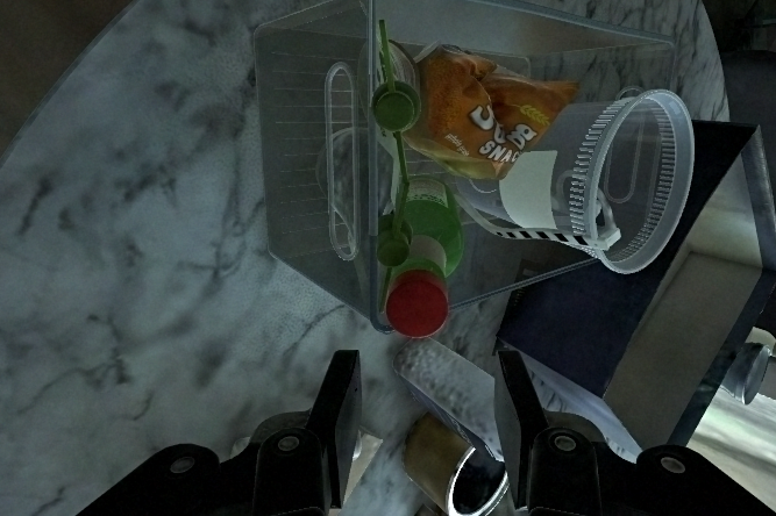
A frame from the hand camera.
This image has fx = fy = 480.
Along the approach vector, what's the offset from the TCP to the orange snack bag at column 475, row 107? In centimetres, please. 17.1 centimetres
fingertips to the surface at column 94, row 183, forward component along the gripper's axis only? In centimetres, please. 11.4 centimetres
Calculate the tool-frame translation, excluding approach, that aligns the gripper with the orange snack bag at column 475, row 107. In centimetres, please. 2.9 centimetres to the right / 7.7 centimetres up
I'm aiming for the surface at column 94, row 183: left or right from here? left
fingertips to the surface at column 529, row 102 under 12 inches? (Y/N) Y
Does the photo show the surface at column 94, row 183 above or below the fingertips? above
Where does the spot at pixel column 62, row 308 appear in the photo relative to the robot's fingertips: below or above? above
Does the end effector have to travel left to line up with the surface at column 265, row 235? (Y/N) Y
